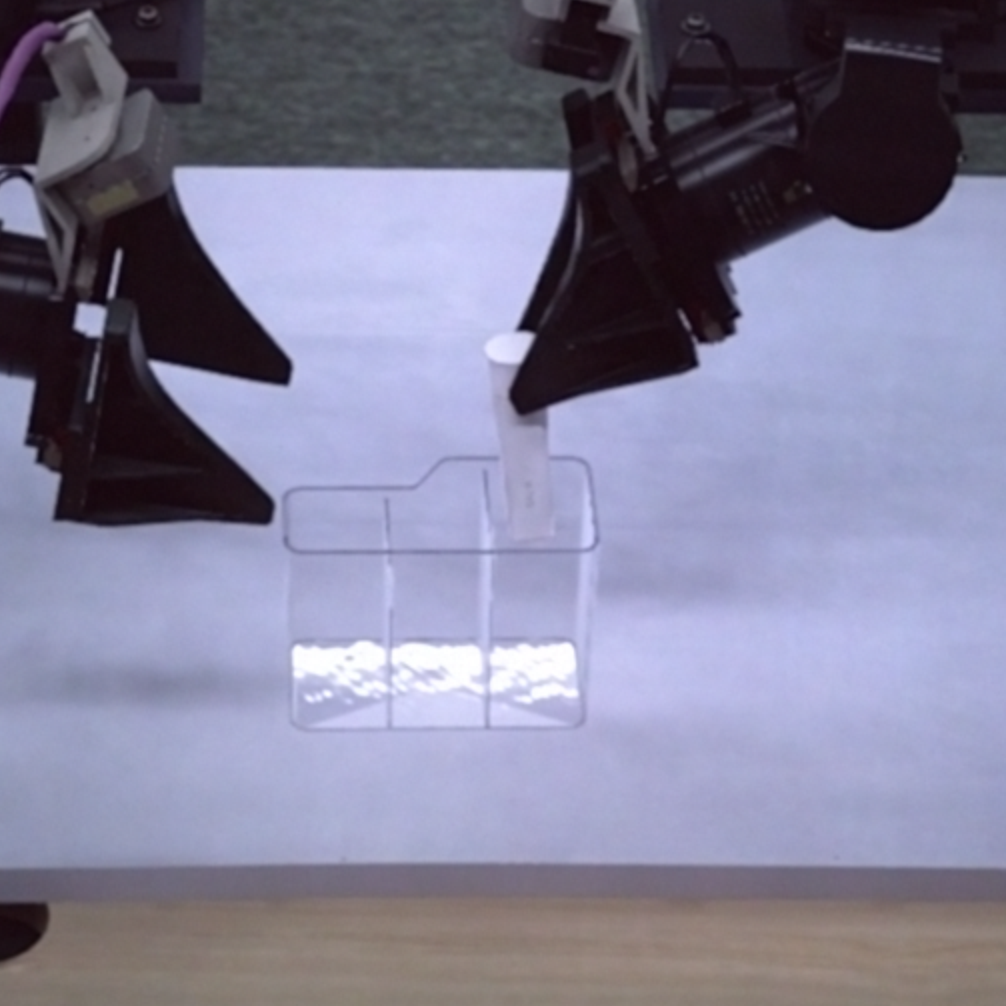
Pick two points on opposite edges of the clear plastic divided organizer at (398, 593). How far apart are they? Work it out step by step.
Actual span ~ 12.8 cm
Opposite edges: (284, 595), (595, 592)
Span in the image = sqrt((595 - 284)**2 + (595 - 592)**2) = 311 px
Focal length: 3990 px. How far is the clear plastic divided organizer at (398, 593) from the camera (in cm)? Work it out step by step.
Distance = focal length * actual span / span in the image = 3990 * 12.8 / 311 = 164.2 cm
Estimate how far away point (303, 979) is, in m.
1.594
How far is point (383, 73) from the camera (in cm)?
320.8
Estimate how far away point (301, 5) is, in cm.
328.4
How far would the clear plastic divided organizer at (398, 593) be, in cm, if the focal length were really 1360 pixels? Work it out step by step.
Distance = focal length * actual span / span in the image = 1360 * 12.8 / 311 = 56.0 cm
